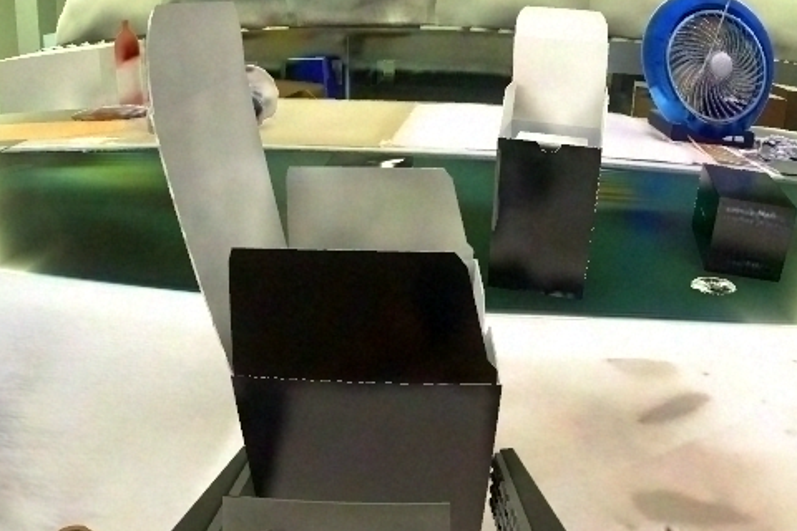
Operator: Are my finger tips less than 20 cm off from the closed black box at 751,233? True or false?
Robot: false
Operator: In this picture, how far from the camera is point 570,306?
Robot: 40.2 cm
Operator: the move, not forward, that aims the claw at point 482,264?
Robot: right 7.4 cm, up 4.0 cm
